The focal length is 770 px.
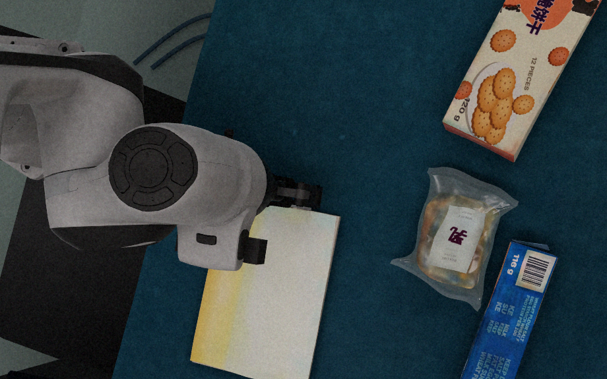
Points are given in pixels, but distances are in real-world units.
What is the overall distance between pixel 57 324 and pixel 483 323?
3.742 ft

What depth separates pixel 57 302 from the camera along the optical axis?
5.547 ft

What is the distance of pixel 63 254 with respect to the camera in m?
1.693

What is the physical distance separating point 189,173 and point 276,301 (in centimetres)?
34.5

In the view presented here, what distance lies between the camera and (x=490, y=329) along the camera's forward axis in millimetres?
824

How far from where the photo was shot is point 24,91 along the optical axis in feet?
1.945

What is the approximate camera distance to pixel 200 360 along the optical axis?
94.5 cm

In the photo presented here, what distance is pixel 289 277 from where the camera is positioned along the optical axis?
921 mm

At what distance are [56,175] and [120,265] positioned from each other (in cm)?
101.5

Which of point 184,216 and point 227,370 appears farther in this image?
point 227,370

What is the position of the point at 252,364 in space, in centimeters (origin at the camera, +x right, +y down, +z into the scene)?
(-6.2, 21.2, 92.6)

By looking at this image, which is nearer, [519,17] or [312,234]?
[519,17]

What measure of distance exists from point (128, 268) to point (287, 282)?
0.815 meters

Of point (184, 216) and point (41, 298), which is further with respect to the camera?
point (41, 298)

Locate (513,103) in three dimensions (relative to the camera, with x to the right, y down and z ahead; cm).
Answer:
(22.6, -9.3, 82.3)

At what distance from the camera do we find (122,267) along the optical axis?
165.5 centimetres

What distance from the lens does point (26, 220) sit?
67.81 inches
